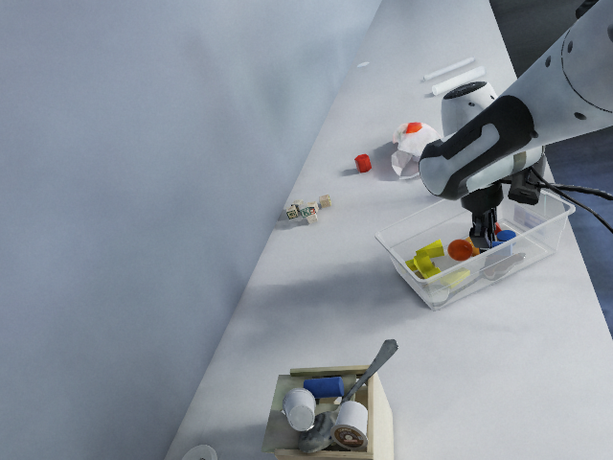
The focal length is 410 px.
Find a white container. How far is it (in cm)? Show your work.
Position in the image: (351, 434)
Opposite edges: (333, 425), (366, 425)
Size in pixels = 366 - 333 = 33 px
Actual size ≈ 4.6 cm
Distance = focal length × actual size / size in pixels = 410 × 4.6 / 33 = 57.2 cm
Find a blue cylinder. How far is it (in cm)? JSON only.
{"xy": [336, 385], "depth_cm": 60.7}
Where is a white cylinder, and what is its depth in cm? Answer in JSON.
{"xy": [437, 90], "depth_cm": 162.7}
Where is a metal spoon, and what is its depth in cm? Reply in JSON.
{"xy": [323, 438], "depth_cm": 57.6}
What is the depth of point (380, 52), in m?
2.41
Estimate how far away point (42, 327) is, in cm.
60.7
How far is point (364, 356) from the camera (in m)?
0.81
